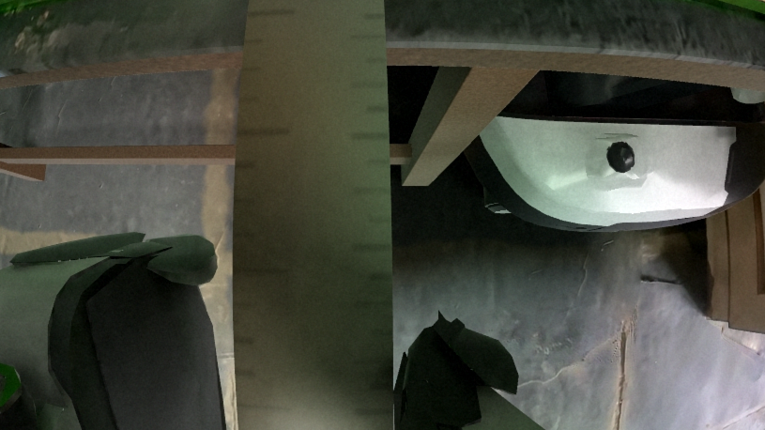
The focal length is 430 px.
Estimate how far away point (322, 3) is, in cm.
8.3
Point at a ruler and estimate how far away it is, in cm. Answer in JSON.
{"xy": [337, 105], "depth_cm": 7.8}
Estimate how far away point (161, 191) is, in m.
0.924
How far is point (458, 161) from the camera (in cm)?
93.7
